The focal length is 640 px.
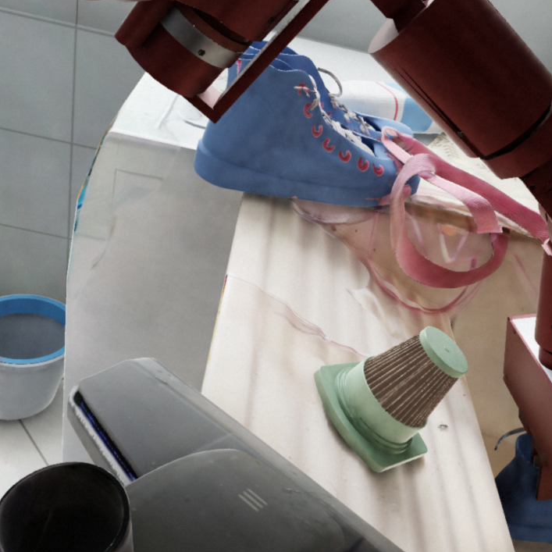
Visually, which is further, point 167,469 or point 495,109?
point 495,109

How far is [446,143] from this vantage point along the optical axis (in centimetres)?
87.7

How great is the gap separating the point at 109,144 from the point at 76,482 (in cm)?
58.7

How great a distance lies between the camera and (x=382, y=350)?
1.882 feet

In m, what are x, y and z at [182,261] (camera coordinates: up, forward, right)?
(0.018, 0.800, -0.117)

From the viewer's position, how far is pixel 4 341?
1.48 m

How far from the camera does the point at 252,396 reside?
41.9cm

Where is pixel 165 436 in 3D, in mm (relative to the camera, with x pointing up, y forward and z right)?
(-81, 321, -56)

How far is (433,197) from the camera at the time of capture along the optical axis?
69.0 cm

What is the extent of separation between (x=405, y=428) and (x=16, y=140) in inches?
50.78

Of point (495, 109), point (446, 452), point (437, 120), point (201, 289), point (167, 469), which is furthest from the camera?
point (201, 289)

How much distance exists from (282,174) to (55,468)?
0.47 meters

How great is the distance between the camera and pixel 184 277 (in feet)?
2.67

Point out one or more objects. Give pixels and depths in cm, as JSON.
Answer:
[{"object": "green vacuum filter", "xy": [403, 384], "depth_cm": 43.9}, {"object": "cream tote bag", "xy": [443, 176], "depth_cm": 67.4}]

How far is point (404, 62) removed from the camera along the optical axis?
0.37 m

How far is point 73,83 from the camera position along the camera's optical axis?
1.38 metres

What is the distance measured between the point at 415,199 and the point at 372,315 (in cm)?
14.7

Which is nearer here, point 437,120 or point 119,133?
point 437,120
